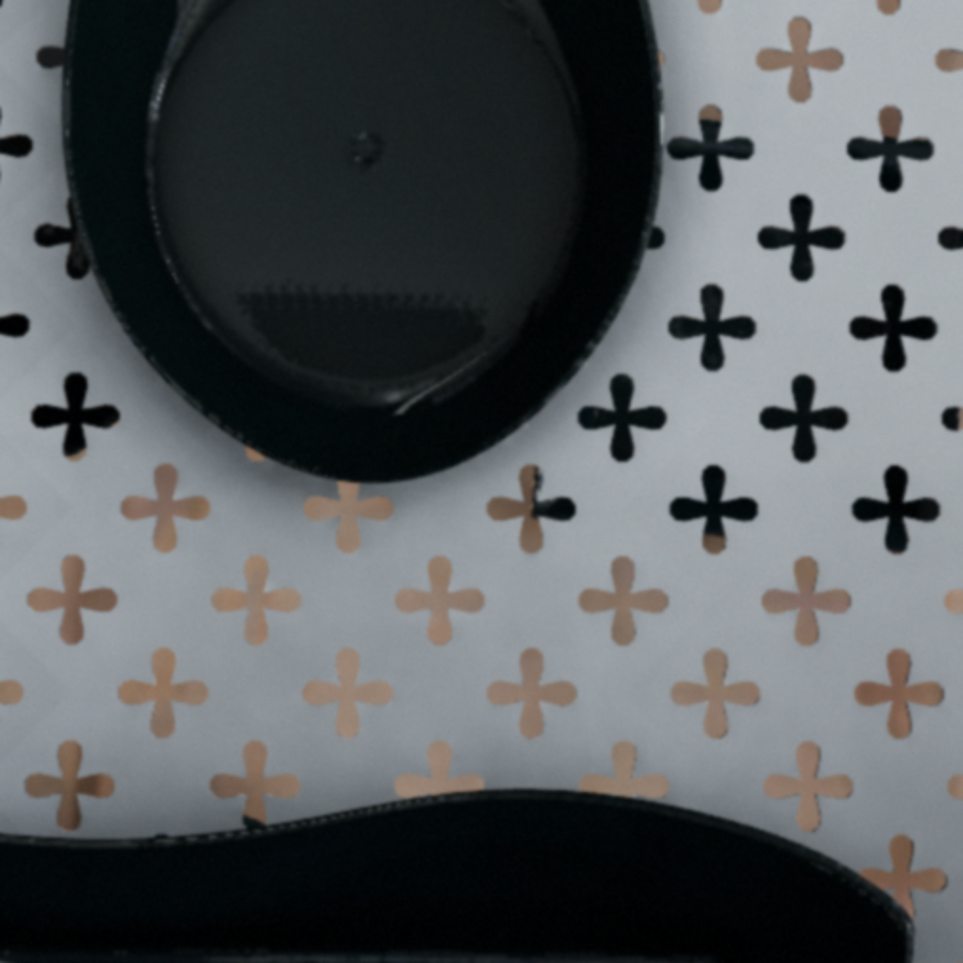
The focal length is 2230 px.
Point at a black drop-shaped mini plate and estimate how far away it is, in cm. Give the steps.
Location: (266, 187)
Opposite edges: (63, 73), (660, 73)
Span in pixels = 660 − 63 = 597 px
True span ≈ 5.0 cm
Distance = focal length × true span ÷ span in pixels = 2230 × 5.0 ÷ 597 = 18.7 cm
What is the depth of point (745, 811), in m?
0.192
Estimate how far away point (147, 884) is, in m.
0.164
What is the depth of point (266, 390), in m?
0.192
